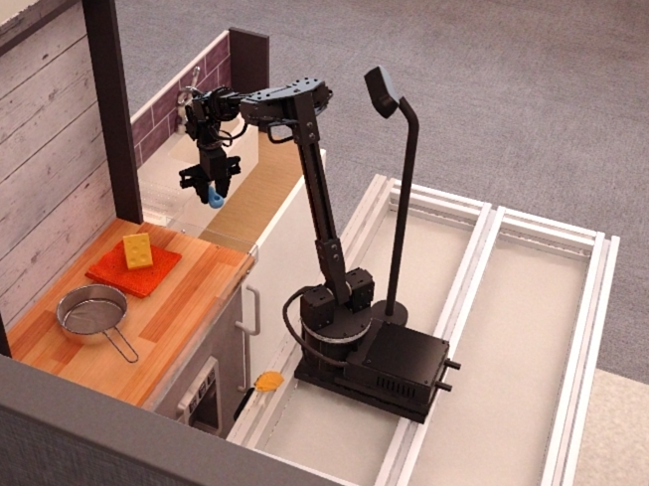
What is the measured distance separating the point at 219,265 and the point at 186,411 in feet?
0.754

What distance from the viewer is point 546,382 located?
4.130ft

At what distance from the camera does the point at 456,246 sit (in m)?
1.474

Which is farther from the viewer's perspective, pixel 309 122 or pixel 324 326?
pixel 324 326

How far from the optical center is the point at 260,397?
1.166m

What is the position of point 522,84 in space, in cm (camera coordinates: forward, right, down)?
(288.5, 66.0, -52.7)

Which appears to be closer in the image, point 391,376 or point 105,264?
point 391,376

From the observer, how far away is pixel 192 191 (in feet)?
4.879

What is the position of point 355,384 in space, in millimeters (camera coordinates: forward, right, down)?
(1142, 41, 188)

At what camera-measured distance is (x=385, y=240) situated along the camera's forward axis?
148.0cm

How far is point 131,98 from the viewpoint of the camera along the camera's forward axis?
2722 mm

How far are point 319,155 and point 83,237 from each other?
49.0cm

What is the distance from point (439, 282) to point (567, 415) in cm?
32.1

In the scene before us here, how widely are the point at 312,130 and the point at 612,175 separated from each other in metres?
1.728

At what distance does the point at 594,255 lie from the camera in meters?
1.411

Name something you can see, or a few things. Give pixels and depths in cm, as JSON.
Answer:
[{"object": "orange napkin", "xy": [114, 265], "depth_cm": 133.0}, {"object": "yellow cheese", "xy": [141, 257], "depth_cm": 132.2}, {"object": "silver metal saucepan", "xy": [100, 305], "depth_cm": 127.4}]

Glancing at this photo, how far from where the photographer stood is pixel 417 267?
143.1cm

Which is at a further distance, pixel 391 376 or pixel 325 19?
pixel 325 19
